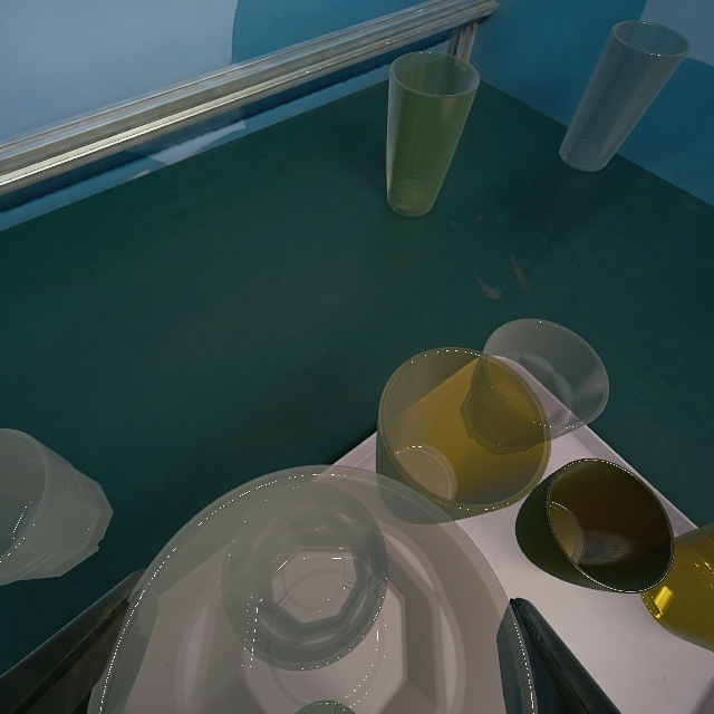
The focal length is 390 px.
Is the brown glass at pixel (x=598, y=532) more remote from the camera than point (x=338, y=167)? Yes or no?
=> No.
The tall green glass at pixel (x=442, y=86) is it farther from camera than the tall amber glass at pixel (x=447, y=402)? Yes or no?
=> Yes.
Distance of the tall pale blue glass at pixel (x=624, y=100) from camera < 0.23 meters? Yes or no?
=> No.
Quick one: depth of point (x=328, y=350) in metres?
=> 0.373 meters.
Could you estimate how far point (x=314, y=431) is from the camera in metres?
=> 0.332 meters.
Roughly how far is the tall pale blue glass at pixel (x=624, y=100) from the tall green glass at pixel (x=442, y=86) in the actual scene in metres?
=> 0.223 meters.
Give the 3D distance separating the brown glass at pixel (x=598, y=532) and the tall amber glass at pixel (x=447, y=402). In metres, please.
=> 0.148 meters.
Let me know the depth of point (x=138, y=13). In metres, please.
=> 0.383 meters.
